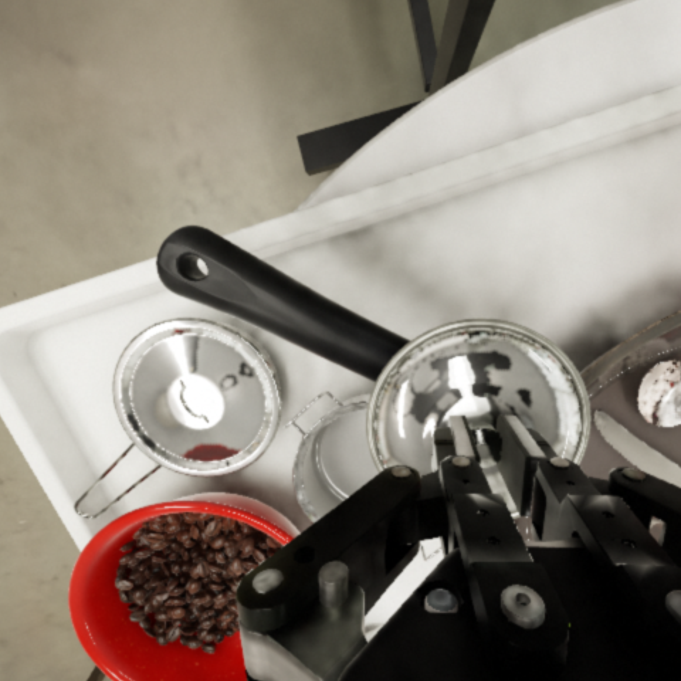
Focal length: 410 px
[request] What's the depth of pixel (196, 335) in this frame in inches? Answer in JSON.
[reply] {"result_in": 9.7}
[request] What's the distance from my viewpoint to pixel (346, 542) in inches? Answer in JSON.
[reply] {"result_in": 3.5}
[request] Let me check the distance from pixel (439, 23) to pixel (588, 40). Use inches. Answer in JSON.
[reply] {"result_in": 31.9}
[request] Could you work out the distance between pixel (439, 317) and pixel (346, 542) in inches? Answer in JSON.
[reply] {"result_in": 7.2}
[request] I want the one farther from the camera, pixel (412, 349) or pixel (439, 317). Answer in JSON.
[reply] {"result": "pixel (439, 317)"}
[request] In the actual world, pixel (196, 335) is how far from pixel (26, 588) in inches? Answer in JSON.
[reply] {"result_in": 60.2}
